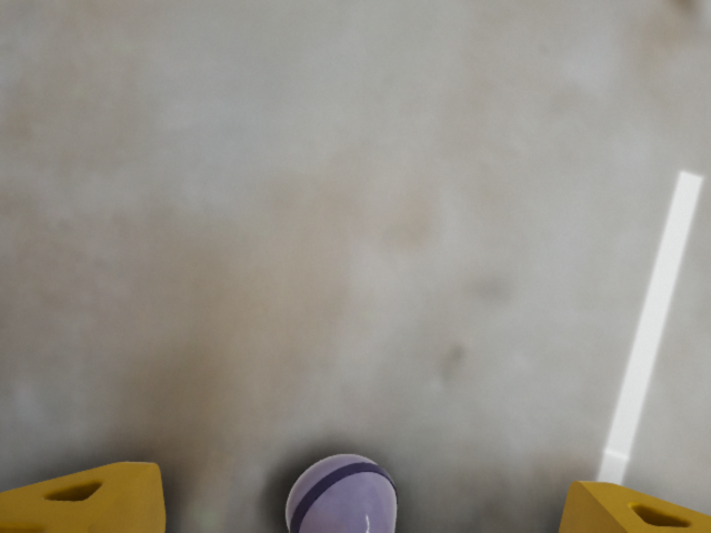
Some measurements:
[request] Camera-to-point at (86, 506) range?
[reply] 7.5 cm
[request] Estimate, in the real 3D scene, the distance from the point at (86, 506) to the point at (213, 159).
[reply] 5.8 cm
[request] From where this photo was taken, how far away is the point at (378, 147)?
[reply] 11.0 cm
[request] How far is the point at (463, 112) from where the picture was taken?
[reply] 11.1 cm
